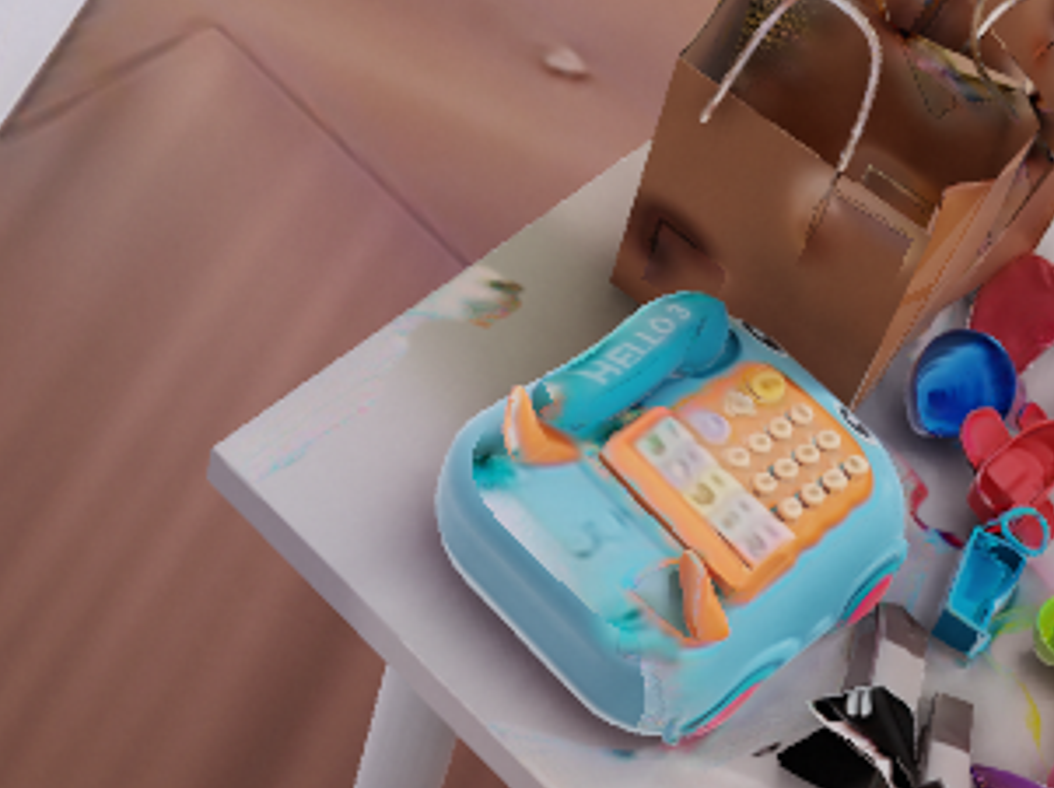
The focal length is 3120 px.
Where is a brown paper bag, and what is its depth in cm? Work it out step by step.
Position in the image: (796, 229)
Opposite edges: (702, 24), (986, 238)
Size in the image = √((986 - 702)² + (238 - 24)²) = 356 px
Actual size ≈ 14.3 cm
Depth = focal length · actual size / size in the image = 3120 · 14.3 / 356 = 125.3 cm
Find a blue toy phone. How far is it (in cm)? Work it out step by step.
Position in the image: (737, 541)
Opposite edges: (525, 643), (818, 383)
Size in the image = √((818 - 525)² + (643 - 383)²) = 392 px
Actual size ≈ 15.3 cm
Depth = focal length · actual size / size in the image = 3120 · 15.3 / 392 = 121.8 cm
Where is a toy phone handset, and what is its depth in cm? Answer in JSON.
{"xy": [618, 358], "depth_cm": 117.4}
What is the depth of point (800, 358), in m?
1.264
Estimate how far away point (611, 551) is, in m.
1.139
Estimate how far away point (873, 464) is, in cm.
120.7
